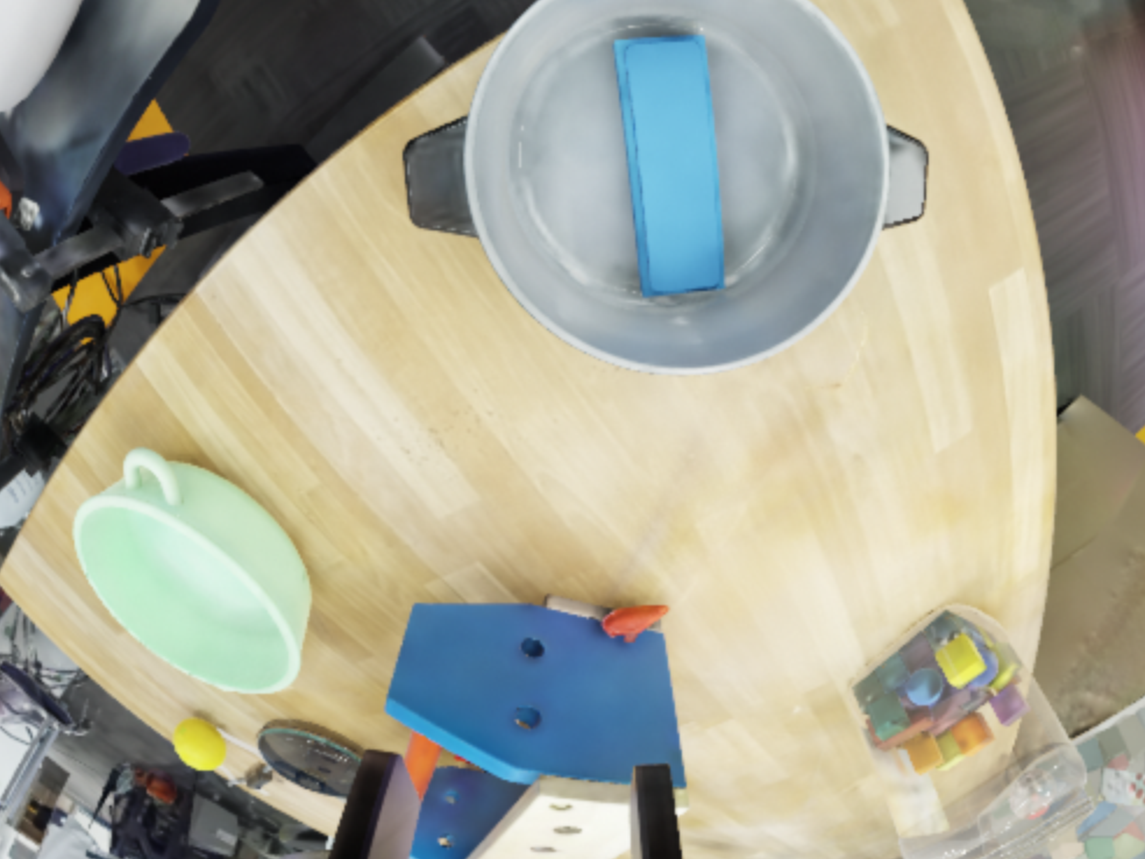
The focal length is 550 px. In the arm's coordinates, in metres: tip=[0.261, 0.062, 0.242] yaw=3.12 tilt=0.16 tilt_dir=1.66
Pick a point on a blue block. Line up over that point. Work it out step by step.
Blue block: at (652, 96)
Where the gripper would land: (548, 406)
Gap right in the picture ≈ 0.038 m
Gap up in the picture ≈ 0.127 m
Picture right, in the arm's axes = (cos(yaw), sin(yaw)) = (cos(3.12), sin(3.12)) = (-1.000, 0.022)
Picture up, in the arm's axes = (-sin(yaw), cos(yaw)) = (-0.022, -1.000)
Move = gap right × picture right + gap up × picture up = 0.038 × (-1.000, 0.022) + 0.127 × (-0.022, -1.000) = (-0.041, -0.126) m
New position = tip + move = (0.261, 0.062) + (-0.041, -0.126) = (0.220, -0.064) m
Distance to move = √((-0.041)² + (-0.126)²) = 0.133 m
Lined up before moving (within 0.02 m)? 0.133 ≥ 0.02, so no
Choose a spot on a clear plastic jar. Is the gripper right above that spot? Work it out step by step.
Clear plastic jar: at (1008, 750)
Where the gripper would land: (548, 406)
Gap right in the picture ≈ 0.262 m
Gap up in the picture ≈ -0.164 m
Picture right, in the arm's axes = (cos(yaw), sin(yaw)) = (cos(3.12), sin(3.12)) = (-1.000, 0.022)
Picture up, in the arm's axes = (-sin(yaw), cos(yaw)) = (-0.022, -1.000)
Move = gap right × picture right + gap up × picture up = 0.262 × (-1.000, 0.022) + (-0.164) × (-0.022, -1.000) = (-0.258, 0.170) m
New position = tip + move = (0.261, 0.062) + (-0.258, 0.170) = (0.003, 0.232) m
Distance to move = √((-0.258)² + 0.170²) = 0.309 m
Lined up (within 0.02 m)? 0.309 ≥ 0.02, so no
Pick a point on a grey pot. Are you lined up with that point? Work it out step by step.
Grey pot: at (536, 206)
Where the gripper would land: (548, 406)
Gap right in the picture ≈ -0.002 m
Gap up in the picture ≈ 0.086 m
Picture right, in the arm's axes = (cos(yaw), sin(yaw)) = (cos(3.12), sin(3.12)) = (-1.000, 0.022)
Picture up, in the arm's axes = (-sin(yaw), cos(yaw)) = (-0.022, -1.000)
Move = gap right × picture right + gap up × picture up = -0.002 × (-1.000, 0.022) + 0.086 × (-0.022, -1.000) = (0.000, -0.086) m
New position = tip + move = (0.261, 0.062) + (0.000, -0.086) = (0.261, -0.024) m
Distance to move = √(0.000² + (-0.086)²) = 0.086 m
Lined up (within 0.02 m)? 0.086 ≥ 0.02, so no
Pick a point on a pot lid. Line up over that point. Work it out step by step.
Pot lid: at (299, 741)
Where the gripper would land: (548, 406)
Gap right in the picture ≈ -0.223 m
Gap up in the picture ≈ -0.307 m
Picture right, in the arm's axes = (cos(yaw), sin(yaw)) = (cos(3.12), sin(3.12)) = (-1.000, 0.022)
Picture up, in the arm's axes = (-sin(yaw), cos(yaw)) = (-0.022, -1.000)
Move = gap right × picture right + gap up × picture up = -0.223 × (-1.000, 0.022) + (-0.307) × (-0.022, -1.000) = (0.230, 0.302) m
New position = tip + move = (0.261, 0.062) + (0.230, 0.302) = (0.491, 0.364) m
Distance to move = √(0.230² + 0.302²) = 0.380 m
Lined up before moving (within 0.02 m)? 0.380 ≥ 0.02, so no
